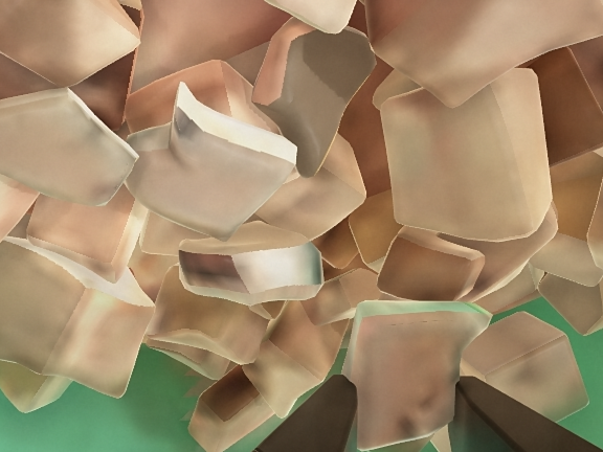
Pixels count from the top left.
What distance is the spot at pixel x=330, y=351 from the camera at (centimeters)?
Maybe 15.9 centimeters.
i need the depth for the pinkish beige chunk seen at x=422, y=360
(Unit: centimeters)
I'd say 9.8 centimeters.
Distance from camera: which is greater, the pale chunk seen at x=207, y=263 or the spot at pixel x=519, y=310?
The spot at pixel x=519, y=310, it's more distant.
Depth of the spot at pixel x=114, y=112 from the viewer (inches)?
Roughly 4.2 inches.
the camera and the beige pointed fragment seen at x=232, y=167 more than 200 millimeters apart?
no
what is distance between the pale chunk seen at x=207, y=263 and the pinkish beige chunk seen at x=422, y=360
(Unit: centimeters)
About 4.0 centimeters apart.
